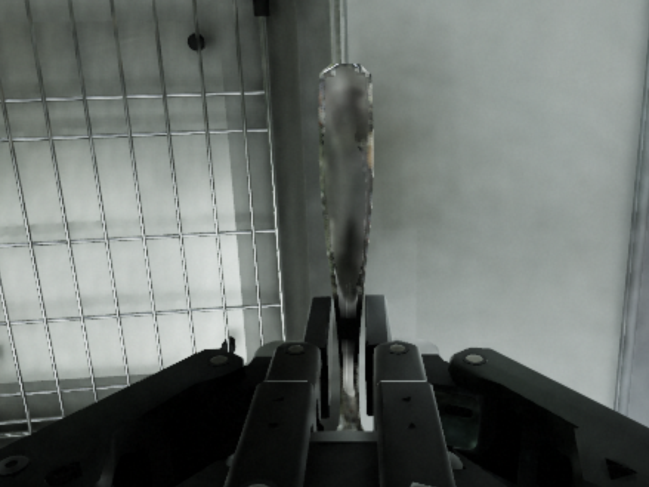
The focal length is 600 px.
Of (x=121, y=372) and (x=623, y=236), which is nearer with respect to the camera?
(x=623, y=236)

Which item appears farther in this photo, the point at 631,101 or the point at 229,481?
the point at 631,101

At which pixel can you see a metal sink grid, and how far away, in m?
(262, 2), 0.416 m

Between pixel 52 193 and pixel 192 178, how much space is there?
0.10 metres

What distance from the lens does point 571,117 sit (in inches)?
9.03

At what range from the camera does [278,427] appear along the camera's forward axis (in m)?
0.11

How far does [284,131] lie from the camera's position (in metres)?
0.46

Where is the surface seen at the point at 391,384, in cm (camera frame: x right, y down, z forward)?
(1.4, 2.9, 12.1)

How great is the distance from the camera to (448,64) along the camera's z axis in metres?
0.22

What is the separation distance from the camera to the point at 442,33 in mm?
219

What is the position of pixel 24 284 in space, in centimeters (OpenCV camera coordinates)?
(-23.6, 3.3, 48.5)

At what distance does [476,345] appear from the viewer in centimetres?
25.2

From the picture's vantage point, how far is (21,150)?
18.09 inches

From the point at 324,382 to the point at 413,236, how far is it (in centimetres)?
9.8

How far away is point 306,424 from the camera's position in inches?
4.33

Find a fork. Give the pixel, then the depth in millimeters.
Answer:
[348,221], 175 millimeters

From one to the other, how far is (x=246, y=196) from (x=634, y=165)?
0.31 meters

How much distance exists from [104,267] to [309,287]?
0.17m

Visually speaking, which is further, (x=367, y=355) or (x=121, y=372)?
(x=121, y=372)
